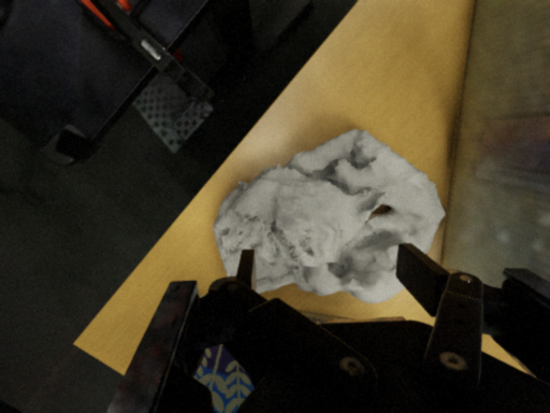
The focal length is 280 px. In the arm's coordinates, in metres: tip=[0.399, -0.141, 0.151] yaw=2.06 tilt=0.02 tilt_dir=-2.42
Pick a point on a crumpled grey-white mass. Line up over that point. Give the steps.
Crumpled grey-white mass: pixel (289, 232)
Going straight down, the gripper lands at: (306, 217)
Offset right in the picture ≈ -0.016 m
Offset up in the picture ≈ -0.012 m
Picture right, in the arm's axes = (cos(yaw), sin(yaw)) = (cos(2.06), sin(2.06)) = (-0.470, 0.883)
Picture up, in the arm's axes = (-sin(yaw), cos(yaw)) = (-0.883, -0.470)
Move = offset right × picture right + offset up × picture up = -0.016 × (-0.470, 0.883) + (-0.012) × (-0.883, -0.470) = (0.018, -0.008) m
New position = tip + move = (0.399, -0.141) + (0.018, -0.008) = (0.417, -0.149) m
Distance to move = √(0.018² + (-0.008)²) = 0.01970 m
Lined up before moving (within 0.02 m)? 0.01970 < 0.02, so yes
